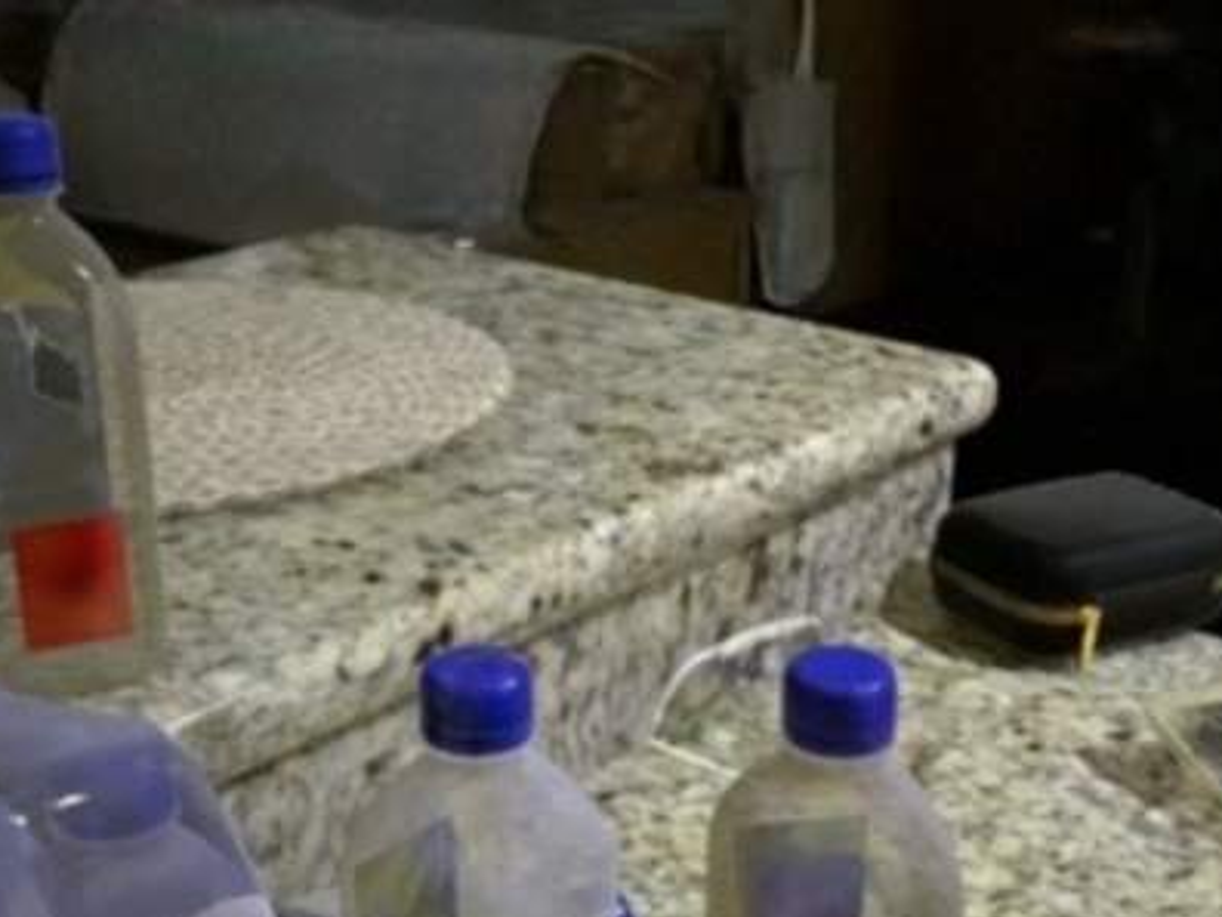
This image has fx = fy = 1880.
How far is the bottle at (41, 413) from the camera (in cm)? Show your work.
Actual size ≈ 15.9 cm
Endpoints: (8, 195), (83, 691)
Size in pixels = √((83 - 8)² + (691 - 195)²) = 502 px
Depth = focal length · actual size / size in pixels = 1880 · 15.9 / 502 = 59.5 cm
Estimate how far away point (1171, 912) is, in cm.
71.6
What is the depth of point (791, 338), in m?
1.011
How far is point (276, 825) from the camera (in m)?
0.671
